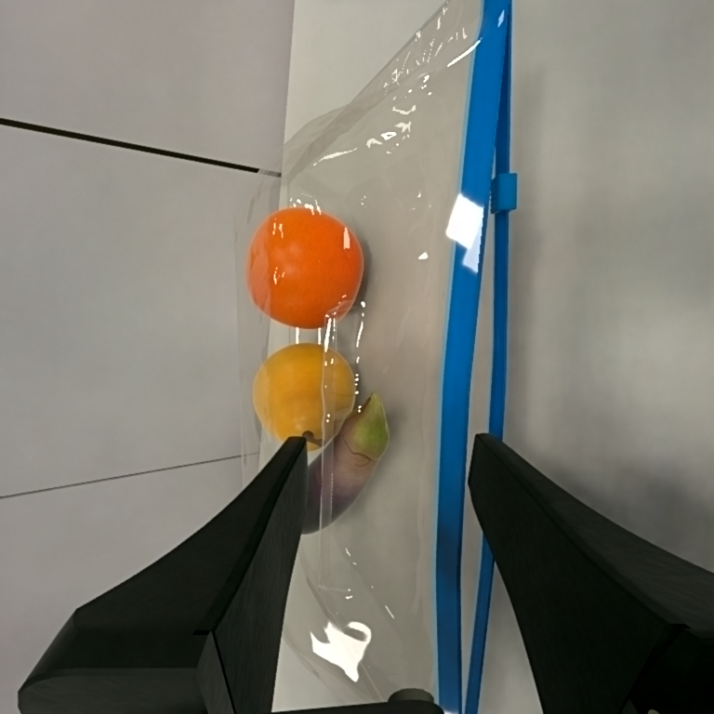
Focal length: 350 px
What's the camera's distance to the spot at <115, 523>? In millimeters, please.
approx. 509 millimetres
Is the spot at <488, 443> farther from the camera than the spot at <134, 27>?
no
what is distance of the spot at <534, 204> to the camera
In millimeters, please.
approx. 138 millimetres
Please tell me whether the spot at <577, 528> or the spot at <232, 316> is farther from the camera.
the spot at <232, 316>
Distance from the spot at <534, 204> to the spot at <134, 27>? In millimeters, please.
approx. 364 millimetres
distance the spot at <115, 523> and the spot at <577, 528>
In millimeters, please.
approx. 623 millimetres
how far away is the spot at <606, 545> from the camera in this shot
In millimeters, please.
approx. 64 millimetres
